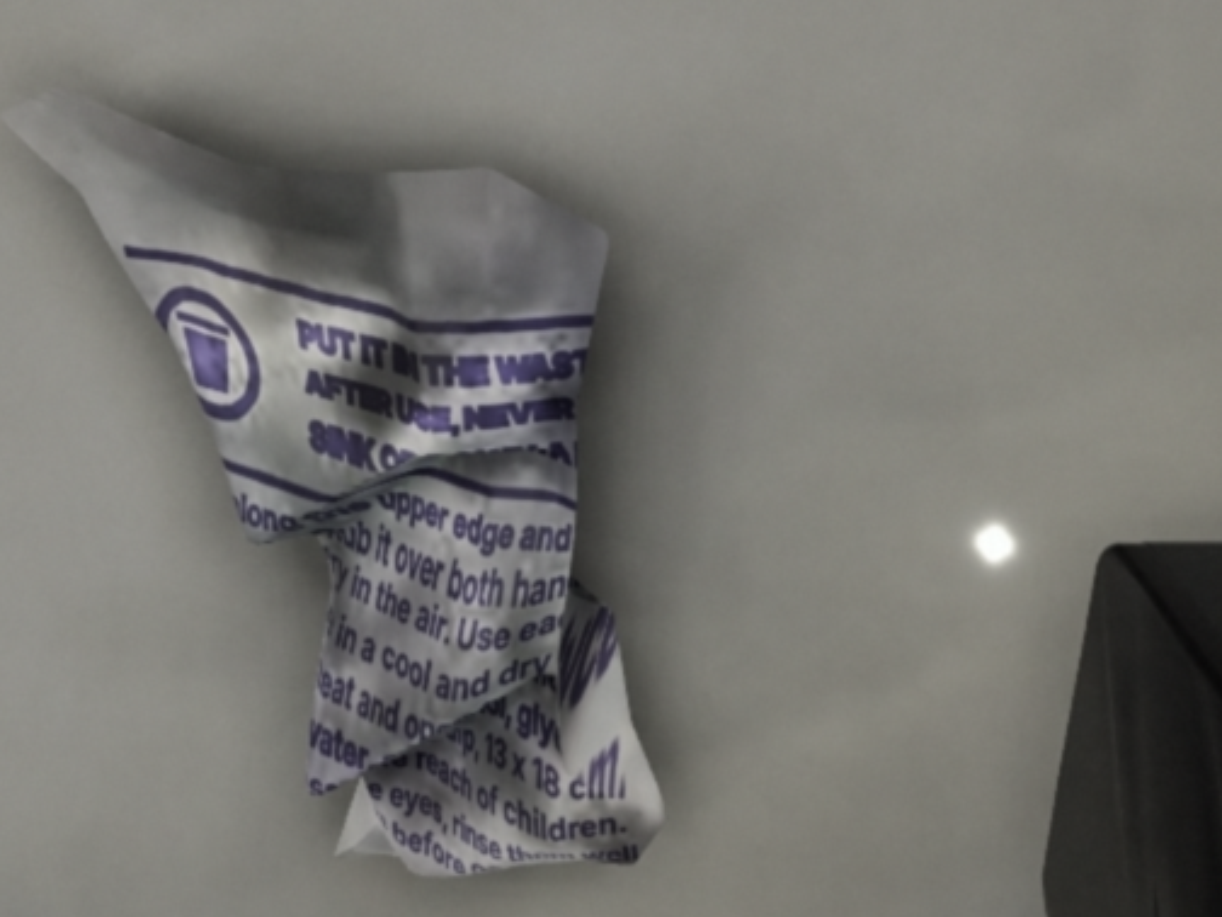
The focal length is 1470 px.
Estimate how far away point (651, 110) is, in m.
0.089
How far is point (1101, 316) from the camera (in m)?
0.094
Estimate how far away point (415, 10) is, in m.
0.087
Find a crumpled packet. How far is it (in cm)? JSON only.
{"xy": [452, 471], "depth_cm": 8.7}
